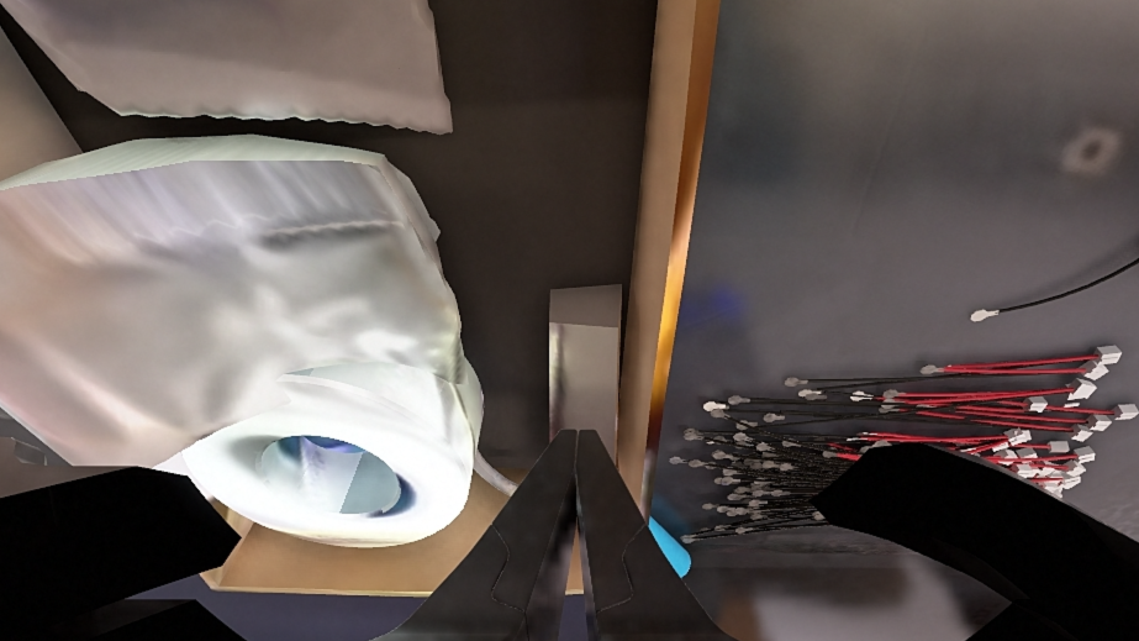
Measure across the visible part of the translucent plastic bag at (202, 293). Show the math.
True span ~ 5.5 cm
Edge pixels: (163, 138), (236, 423)
Apparent span = sqrt((236 - 163)**2 + (423 - 138)**2) = 294 px
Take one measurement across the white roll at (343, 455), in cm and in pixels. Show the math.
True span ~ 6.9 cm
Edge pixels: (186, 463), (476, 449)
Apparent span = sqrt((476 - 186)**2 + (463 - 449)**2) = 290 px
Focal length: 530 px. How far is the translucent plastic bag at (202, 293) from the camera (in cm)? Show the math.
Distance from the camera = focal length * true span / apparent span = 530 * 5.5 / 294 = 9.9 cm
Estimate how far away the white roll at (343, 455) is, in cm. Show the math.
Distance from the camera = focal length * true span / apparent span = 530 * 6.9 / 290 = 12.6 cm
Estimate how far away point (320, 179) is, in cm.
9.6
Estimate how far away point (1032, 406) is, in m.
0.180
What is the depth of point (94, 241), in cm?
8.4
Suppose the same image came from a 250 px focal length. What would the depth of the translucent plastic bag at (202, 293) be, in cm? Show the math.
Distance from the camera = focal length * true span / apparent span = 250 * 5.5 / 294 = 4.7 cm
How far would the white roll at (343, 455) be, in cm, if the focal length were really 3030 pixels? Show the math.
Distance from the camera = focal length * true span / apparent span = 3030 * 6.9 / 290 = 72.1 cm
